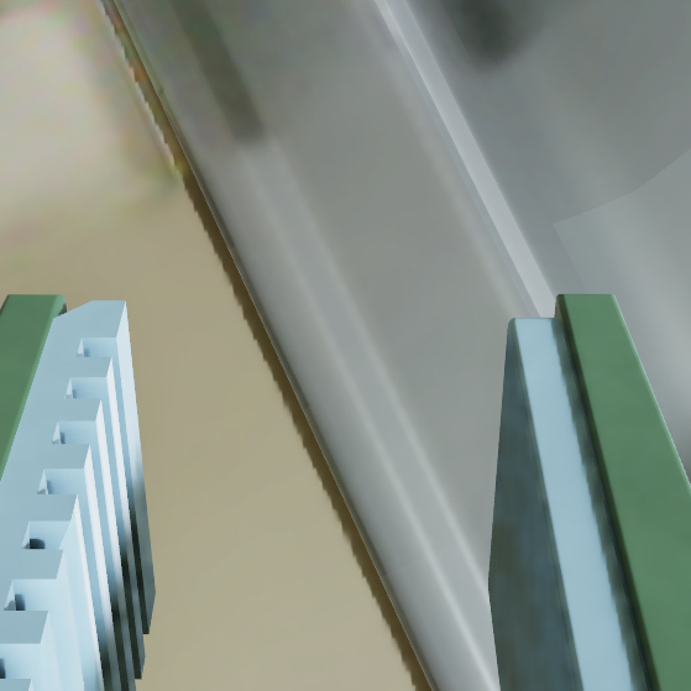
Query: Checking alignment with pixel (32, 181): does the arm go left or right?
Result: left
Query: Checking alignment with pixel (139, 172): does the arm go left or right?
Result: left
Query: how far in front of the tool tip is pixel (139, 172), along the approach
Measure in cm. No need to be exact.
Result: 12 cm
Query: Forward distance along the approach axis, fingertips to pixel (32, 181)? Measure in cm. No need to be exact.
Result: 12 cm
